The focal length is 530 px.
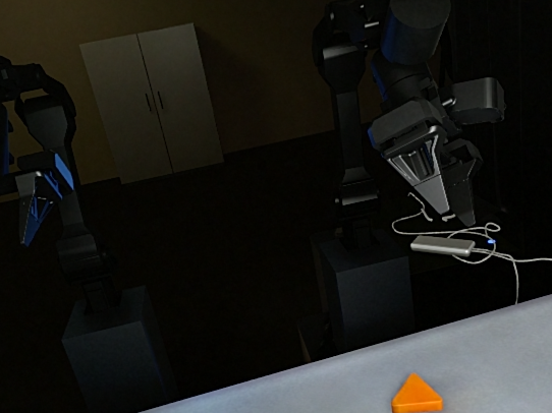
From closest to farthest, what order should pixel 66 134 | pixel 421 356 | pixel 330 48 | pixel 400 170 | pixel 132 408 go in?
pixel 400 170 < pixel 421 356 < pixel 330 48 < pixel 66 134 < pixel 132 408

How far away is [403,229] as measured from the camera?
124.0 centimetres

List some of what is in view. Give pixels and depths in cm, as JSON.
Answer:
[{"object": "small hub", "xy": [422, 246], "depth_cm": 111.0}, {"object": "orange triangular block", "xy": [426, 397], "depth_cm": 62.1}]

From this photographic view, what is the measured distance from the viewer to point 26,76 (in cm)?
79.7

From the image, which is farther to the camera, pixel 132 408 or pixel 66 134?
pixel 132 408

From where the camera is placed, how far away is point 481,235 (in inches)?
44.99

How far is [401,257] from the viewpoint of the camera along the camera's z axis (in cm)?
98.5

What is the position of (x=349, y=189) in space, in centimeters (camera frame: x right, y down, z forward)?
(13.0, -2.9, 94.1)

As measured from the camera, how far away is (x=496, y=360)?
0.678m

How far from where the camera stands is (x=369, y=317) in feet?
3.334

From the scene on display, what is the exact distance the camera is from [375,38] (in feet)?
1.987

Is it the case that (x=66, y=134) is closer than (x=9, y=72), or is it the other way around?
(x=9, y=72)

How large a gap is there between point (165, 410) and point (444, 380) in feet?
1.194

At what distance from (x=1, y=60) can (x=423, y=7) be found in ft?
1.684

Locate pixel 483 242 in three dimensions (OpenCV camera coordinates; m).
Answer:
(0.433, 0.076, 1.112)

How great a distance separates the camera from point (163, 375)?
103.0 centimetres

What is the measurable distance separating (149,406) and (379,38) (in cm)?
77.8

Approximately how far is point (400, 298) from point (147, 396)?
20.20 inches
